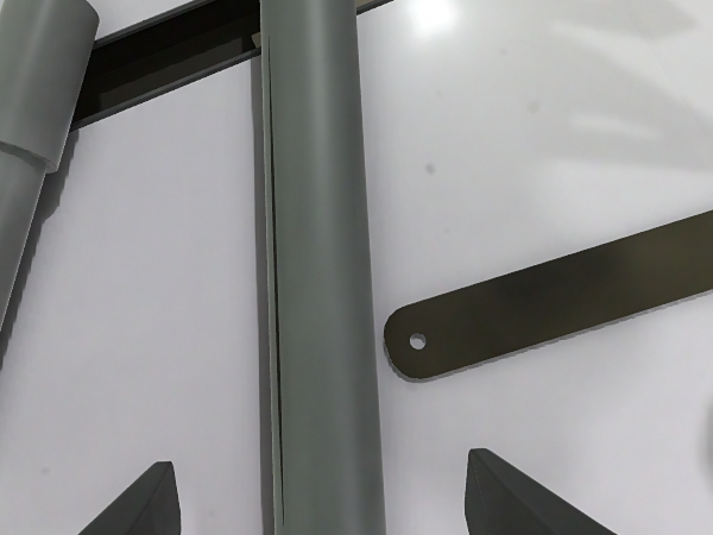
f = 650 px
> What is the projected distance from the fingertips to point x=506, y=315 along the approach direction?
a: 0.11 m b: 0.07 m c: 0.05 m d: 0.17 m
b: 0.07 m
> how far is the dark flat blade seen at x=458, y=331 off the gripper centerline, left or right?
a: 0.04 m to the left b: 0.04 m to the right
b: 0.04 m to the right
> How much should the end effector move right or left, up or down, and forward or back to get to the short gray pipe seen at x=30, y=106?
a: 0.07 m to the left, 0.05 m up, 0.09 m forward b: 0.07 m to the right, 0.05 m down, 0.09 m forward c: 0.07 m to the left, 0.05 m down, 0.09 m forward d: 0.07 m to the right, 0.05 m up, 0.09 m forward
a: 0.07 m to the left, 0.05 m up, 0.09 m forward
